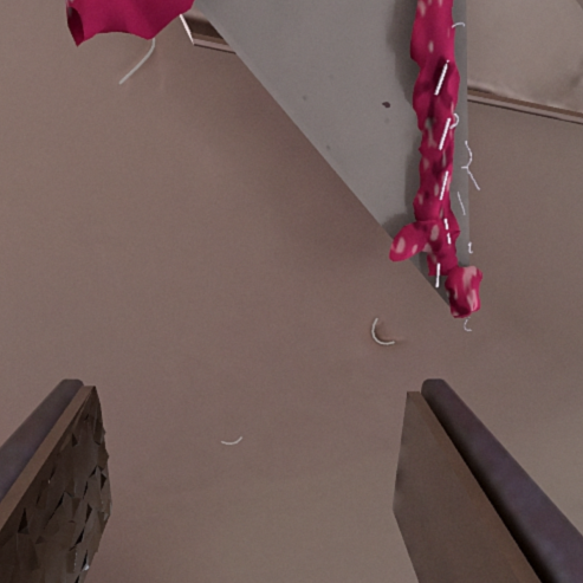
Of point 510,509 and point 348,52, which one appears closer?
point 510,509

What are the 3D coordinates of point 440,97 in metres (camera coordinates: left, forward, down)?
(-0.045, 0.163, -0.058)

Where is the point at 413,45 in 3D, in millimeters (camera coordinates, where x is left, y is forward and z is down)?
(-35, 155, -70)

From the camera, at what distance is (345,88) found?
16.4cm

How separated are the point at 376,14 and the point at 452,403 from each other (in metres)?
0.127

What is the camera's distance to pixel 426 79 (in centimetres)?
15.9

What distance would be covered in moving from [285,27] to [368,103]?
34mm

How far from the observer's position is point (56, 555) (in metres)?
0.060

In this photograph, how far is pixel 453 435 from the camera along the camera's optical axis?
2.72 inches

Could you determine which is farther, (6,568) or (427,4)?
(427,4)

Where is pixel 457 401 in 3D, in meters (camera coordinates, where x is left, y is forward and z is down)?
(-0.025, 0.075, 0.017)

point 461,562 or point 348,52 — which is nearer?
point 461,562

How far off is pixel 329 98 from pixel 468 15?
0.054 metres

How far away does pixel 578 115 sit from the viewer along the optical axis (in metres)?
0.192

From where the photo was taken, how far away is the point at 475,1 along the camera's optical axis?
0.173m

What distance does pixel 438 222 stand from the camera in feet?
0.581

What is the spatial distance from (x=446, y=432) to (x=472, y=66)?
0.490 feet

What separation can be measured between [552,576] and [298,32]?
15.3cm

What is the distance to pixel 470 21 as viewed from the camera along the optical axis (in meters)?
0.175

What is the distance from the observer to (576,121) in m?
0.201

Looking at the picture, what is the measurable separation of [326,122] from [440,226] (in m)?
0.052
